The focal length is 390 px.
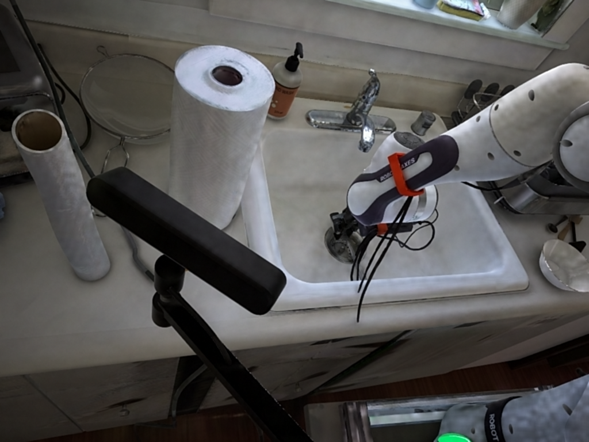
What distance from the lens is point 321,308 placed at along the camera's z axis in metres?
0.690

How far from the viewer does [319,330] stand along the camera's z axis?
673mm

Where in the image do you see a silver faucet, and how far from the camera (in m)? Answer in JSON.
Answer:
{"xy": [317, 121], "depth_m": 0.945}

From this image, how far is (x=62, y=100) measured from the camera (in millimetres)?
770

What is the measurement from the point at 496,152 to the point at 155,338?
1.828ft

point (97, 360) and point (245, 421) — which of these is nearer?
point (97, 360)

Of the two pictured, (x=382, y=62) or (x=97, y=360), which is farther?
(x=382, y=62)

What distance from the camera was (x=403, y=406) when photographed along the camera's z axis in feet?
2.399

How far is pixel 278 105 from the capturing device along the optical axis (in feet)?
2.880

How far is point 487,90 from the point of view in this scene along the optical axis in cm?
108.8

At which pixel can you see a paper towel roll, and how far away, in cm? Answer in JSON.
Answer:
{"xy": [212, 176], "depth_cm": 58.5}

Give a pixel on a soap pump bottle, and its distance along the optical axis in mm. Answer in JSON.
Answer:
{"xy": [283, 94], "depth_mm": 852}

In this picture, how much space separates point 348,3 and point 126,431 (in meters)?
1.384

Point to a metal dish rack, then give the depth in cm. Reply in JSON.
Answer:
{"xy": [520, 203], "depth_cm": 90.7}

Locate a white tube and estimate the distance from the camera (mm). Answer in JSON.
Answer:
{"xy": [67, 186], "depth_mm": 430}

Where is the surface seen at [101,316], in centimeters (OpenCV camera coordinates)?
(-28.4, 14.1, 57.6)

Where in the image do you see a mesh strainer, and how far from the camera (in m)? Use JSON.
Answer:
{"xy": [146, 95], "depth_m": 0.821}

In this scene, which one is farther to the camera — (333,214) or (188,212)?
(333,214)

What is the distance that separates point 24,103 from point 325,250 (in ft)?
2.253

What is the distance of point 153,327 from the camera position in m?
0.589

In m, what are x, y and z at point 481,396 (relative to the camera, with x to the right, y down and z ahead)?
(0.377, 0.354, 0.790)

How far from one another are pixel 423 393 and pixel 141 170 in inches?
57.71

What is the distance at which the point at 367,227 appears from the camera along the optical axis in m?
0.843
